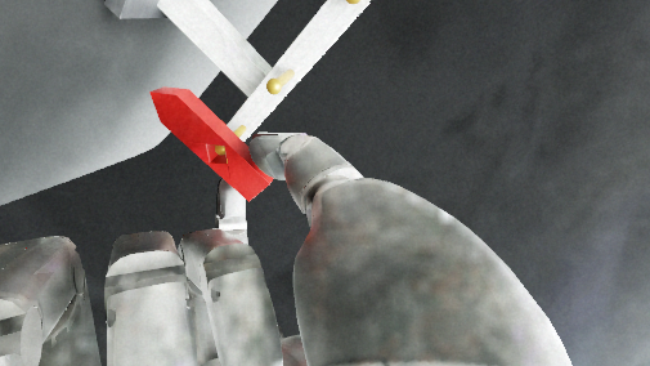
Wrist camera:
Which has the lower depth value, the red tag at (198, 128) or point (130, 325)? Reply in plain English.
Closer: point (130, 325)
Which has the lower depth value, point (318, 222) or point (94, 27)? Reply in plain English.
Closer: point (318, 222)
Which has the lower depth value, point (58, 333) or point (165, 123)? Reply in plain English.
Closer: point (58, 333)
How much distance separates the camera from point (394, 297)? (in mm) Reply in plain English.
44 mm from the camera.
Let me know the depth of point (76, 281). (in mm) Reply in plain English.
Its depth is about 58 mm.
